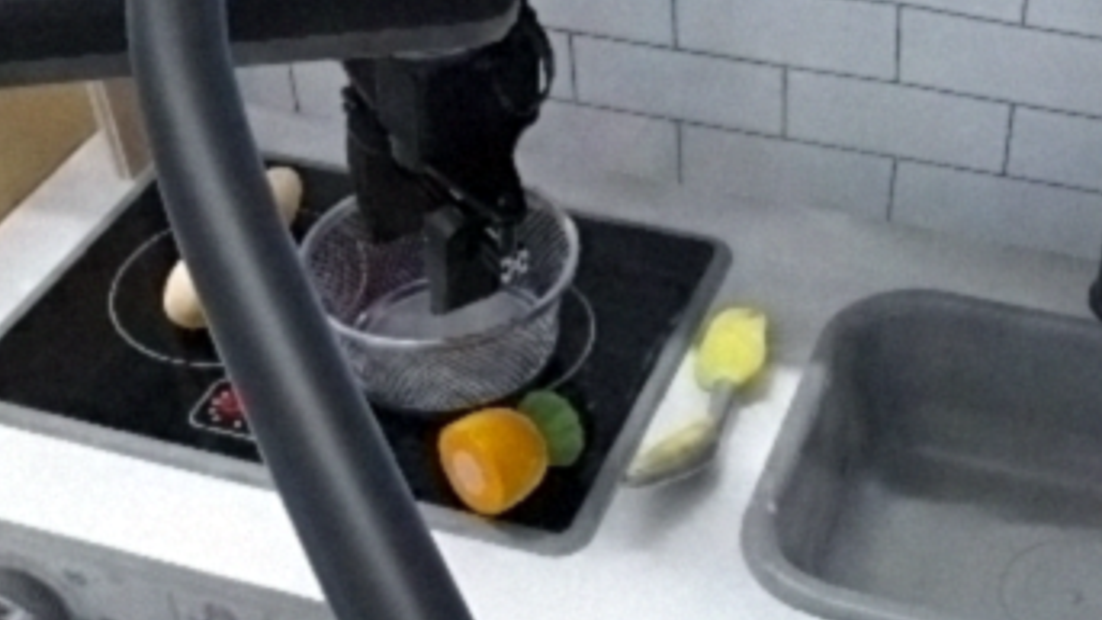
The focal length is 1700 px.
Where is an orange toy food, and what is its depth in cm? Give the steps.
Location: (473, 464)
Edges: (450, 480), (577, 416)
Size in pixels = sqrt((577 - 450)^2 + (480 - 416)^2) = 142 px
Actual size ≈ 5.3 cm
Depth = focal length * actual size / size in pixels = 1700 * 5.3 / 142 = 63.5 cm
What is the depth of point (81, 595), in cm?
66.7
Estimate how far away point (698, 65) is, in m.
0.748
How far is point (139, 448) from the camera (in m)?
0.657
